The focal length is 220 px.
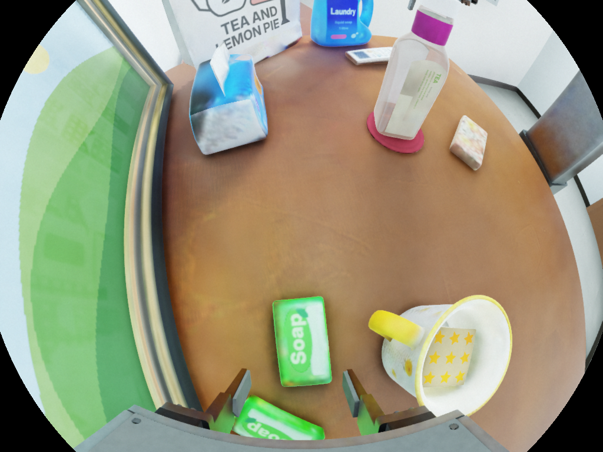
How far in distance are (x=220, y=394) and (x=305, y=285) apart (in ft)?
0.433

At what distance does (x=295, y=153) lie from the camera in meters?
0.264

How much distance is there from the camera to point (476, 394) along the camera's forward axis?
3.86 inches

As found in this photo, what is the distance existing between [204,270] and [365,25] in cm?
58.2

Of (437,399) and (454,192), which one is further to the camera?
(454,192)

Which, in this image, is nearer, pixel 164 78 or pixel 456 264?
pixel 456 264

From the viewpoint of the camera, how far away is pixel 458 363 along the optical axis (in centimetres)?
12.7

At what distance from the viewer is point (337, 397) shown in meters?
0.170

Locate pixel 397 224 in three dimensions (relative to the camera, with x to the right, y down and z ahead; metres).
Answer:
(0.108, -0.002, 0.231)

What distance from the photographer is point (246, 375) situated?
5.11 inches

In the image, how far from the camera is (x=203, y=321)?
0.198 metres

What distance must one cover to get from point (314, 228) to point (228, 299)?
11.6 cm

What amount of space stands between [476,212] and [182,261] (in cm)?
37.7

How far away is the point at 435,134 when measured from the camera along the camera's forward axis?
280 millimetres

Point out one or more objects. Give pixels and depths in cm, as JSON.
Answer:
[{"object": "blue tissue pack", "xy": [219, 110], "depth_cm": 20.6}, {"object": "small patterned box", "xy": [467, 140], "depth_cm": 25.5}, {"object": "small green package", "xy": [304, 316], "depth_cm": 18.0}, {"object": "plastic drink bottle", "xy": [414, 85], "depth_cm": 18.1}, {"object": "red round coaster", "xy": [416, 142], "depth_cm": 26.9}, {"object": "white remote control", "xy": [365, 56], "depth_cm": 33.2}]

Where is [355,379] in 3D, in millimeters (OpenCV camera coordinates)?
(37, 107, 124)

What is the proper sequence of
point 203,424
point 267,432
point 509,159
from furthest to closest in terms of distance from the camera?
point 509,159 > point 267,432 > point 203,424

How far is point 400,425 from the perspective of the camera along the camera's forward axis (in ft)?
0.197
